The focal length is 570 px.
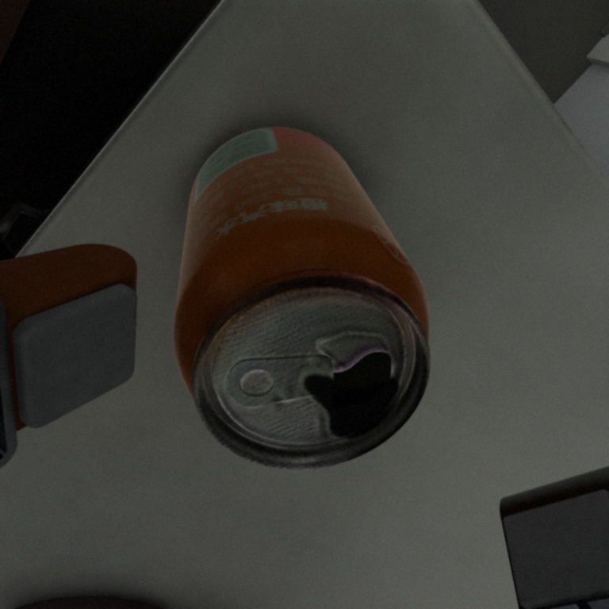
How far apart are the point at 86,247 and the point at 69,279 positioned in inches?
0.52

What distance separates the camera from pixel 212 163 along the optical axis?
19.5 cm

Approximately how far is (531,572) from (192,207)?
0.139 metres

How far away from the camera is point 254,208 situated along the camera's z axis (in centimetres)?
14.1

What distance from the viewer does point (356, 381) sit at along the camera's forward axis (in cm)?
13.8

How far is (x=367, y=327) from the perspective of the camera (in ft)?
0.429

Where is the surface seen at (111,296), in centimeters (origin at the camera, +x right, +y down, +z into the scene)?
(-3.5, -0.2, 10.4)

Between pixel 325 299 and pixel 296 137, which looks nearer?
pixel 325 299

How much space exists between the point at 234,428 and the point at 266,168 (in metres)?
0.074

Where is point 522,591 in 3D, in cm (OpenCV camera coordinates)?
(4.9, 6.5, 13.0)

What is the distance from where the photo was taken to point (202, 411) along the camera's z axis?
0.432 ft

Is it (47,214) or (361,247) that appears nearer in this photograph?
(361,247)

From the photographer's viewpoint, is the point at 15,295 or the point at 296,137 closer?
the point at 15,295

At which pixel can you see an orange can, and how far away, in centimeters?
(260, 350), 13.0 centimeters

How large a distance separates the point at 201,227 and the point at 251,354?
0.044 meters

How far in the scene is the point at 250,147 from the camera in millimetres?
187

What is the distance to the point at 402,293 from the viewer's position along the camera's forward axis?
13.2 cm

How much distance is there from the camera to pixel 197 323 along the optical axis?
0.130 meters
